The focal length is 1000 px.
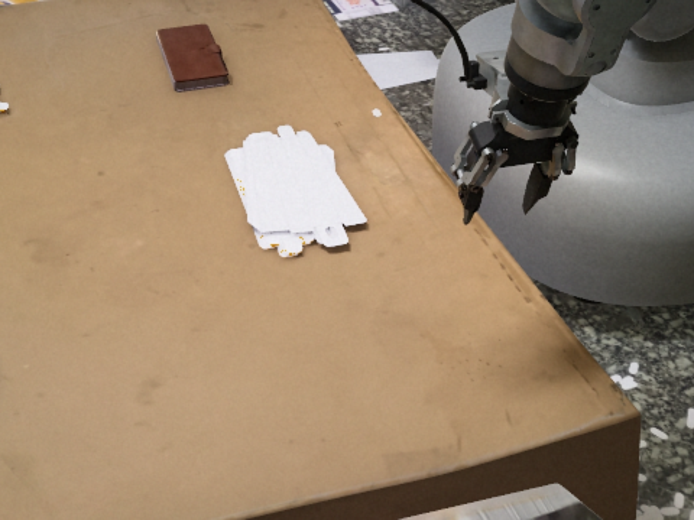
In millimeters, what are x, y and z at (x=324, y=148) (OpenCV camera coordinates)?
(-31, -153, 1364)

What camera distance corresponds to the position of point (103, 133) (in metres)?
1.386

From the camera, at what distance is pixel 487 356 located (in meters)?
1.078

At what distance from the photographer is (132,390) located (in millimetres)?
1026

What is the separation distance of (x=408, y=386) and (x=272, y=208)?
32.4cm

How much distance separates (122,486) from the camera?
93.3 cm

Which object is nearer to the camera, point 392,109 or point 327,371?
point 327,371

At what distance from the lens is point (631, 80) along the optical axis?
1.288m

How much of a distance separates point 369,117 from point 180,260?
0.390 m

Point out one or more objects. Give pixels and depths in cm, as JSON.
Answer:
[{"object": "brown phone case", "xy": [193, 68], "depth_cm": 149.3}, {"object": "carton blank", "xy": [307, 181], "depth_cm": 129.5}]

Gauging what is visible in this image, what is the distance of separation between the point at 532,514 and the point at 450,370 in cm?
17.3

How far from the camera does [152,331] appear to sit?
1.094 m

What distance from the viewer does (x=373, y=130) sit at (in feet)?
4.601

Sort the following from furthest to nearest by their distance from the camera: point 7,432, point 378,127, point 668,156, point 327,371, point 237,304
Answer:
point 378,127, point 668,156, point 237,304, point 327,371, point 7,432

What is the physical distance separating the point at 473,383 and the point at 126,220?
48.4cm

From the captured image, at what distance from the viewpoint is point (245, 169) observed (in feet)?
4.315

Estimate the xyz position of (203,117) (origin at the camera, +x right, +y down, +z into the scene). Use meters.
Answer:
(-0.206, -0.204, 1.427)

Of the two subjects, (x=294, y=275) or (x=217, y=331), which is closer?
(x=217, y=331)
